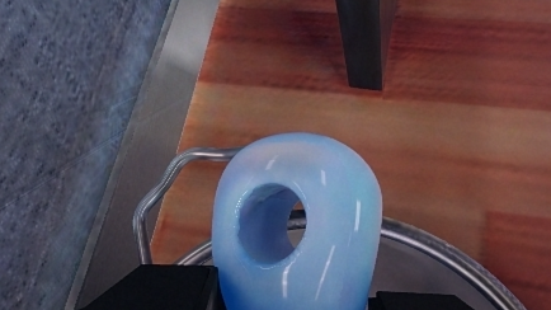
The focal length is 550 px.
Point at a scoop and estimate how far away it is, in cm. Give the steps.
Position in the image: (315, 289)
Edge pixels: (219, 284), (370, 284)
Apparent span = 370 - 219 = 151 px
True span ≈ 1.8 cm
Distance = focal length * true span / apparent span = 550 * 1.8 / 151 = 6.6 cm
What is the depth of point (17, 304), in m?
0.153
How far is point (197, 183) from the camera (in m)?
0.158
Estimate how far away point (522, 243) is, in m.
0.136
